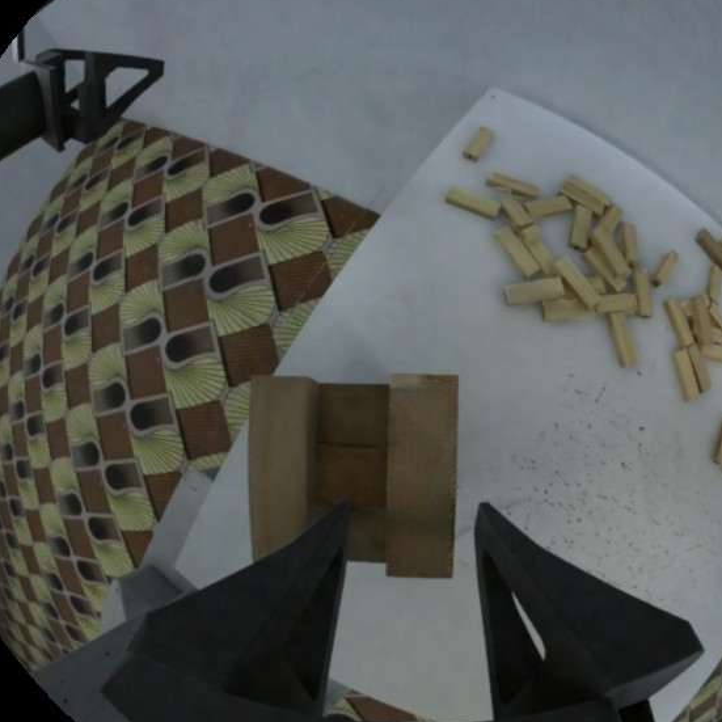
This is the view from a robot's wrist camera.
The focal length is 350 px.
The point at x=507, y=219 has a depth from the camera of 285 millimetres.
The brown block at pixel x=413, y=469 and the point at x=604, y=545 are 261 millimetres apart.
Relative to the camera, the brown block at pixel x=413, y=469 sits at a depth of 108 millimetres.
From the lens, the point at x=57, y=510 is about 903 millimetres away.
